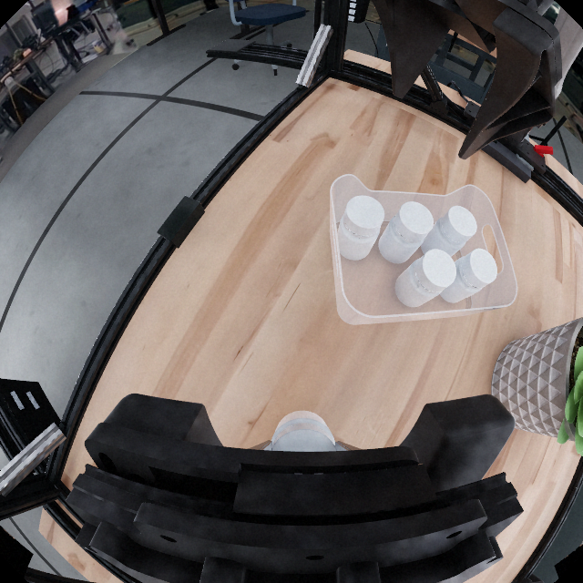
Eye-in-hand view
I'd like to know how much farther pixel <279, 399> is than pixel <414, 17> from where the camera is. Measure in cm. A rough figure will do. Digits only.
17
How much distance separates the camera from the white pill bottle near <416, 297>? Measure in cm. A rough figure will do. Digits only.
25
So how far away from us is pixel <63, 223> in this picture? Measure in cm. A rough figure will do. Digits only.
123
Estimate the distance between the camera and pixel <217, 149>. Measure in cm. A rough figure will do. Digits only.
132
Find the distance between pixel <331, 318> and the camera. Measure in cm. A rough figure will do. Digits only.
29
Between pixel <414, 17> and the white pill bottle near <416, 297>, how far is it? Measure in cm. A rough figure will do. Digits only.
25
